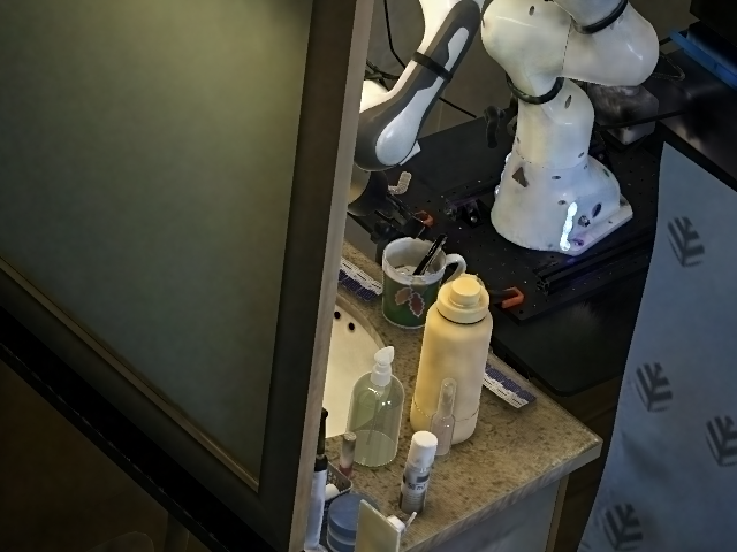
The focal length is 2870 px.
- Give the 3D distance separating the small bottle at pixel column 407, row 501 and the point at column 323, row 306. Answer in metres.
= 0.53
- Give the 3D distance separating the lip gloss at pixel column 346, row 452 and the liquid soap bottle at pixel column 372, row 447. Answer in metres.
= 0.09
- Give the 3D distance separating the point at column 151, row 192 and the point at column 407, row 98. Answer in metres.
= 0.38
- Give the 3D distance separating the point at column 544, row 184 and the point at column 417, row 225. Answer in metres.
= 0.33
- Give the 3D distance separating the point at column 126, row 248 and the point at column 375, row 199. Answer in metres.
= 0.41
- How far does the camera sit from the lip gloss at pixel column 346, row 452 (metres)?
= 3.81
